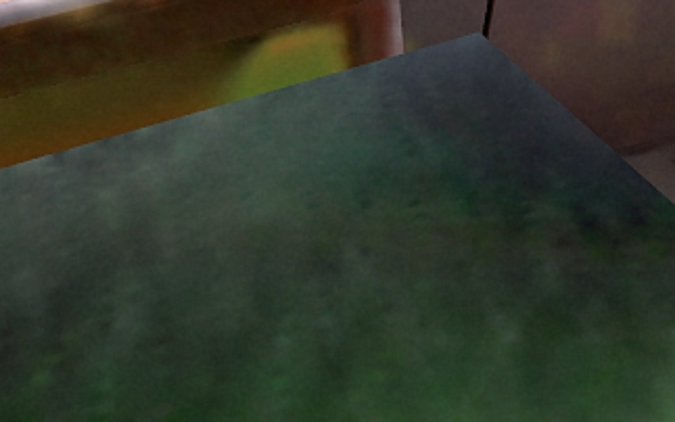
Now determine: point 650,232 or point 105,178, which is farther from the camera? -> point 105,178
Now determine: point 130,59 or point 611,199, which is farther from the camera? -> point 130,59
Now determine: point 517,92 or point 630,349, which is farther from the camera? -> point 517,92
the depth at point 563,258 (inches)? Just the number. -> 4.6
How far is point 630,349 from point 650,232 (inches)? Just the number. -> 0.9
